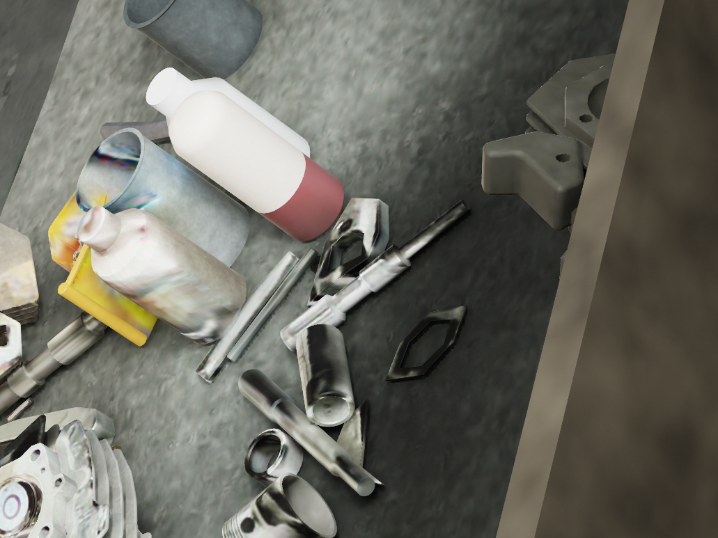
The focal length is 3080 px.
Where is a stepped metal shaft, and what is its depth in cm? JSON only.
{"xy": [393, 263], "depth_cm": 189.8}
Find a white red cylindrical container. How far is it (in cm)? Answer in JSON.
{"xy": [208, 130], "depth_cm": 191.5}
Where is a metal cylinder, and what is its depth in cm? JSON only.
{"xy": [321, 367], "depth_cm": 187.2}
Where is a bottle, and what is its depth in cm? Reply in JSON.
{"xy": [176, 264], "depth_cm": 196.7}
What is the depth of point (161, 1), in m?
2.18
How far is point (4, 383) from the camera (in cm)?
214.8
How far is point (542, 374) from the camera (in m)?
1.41
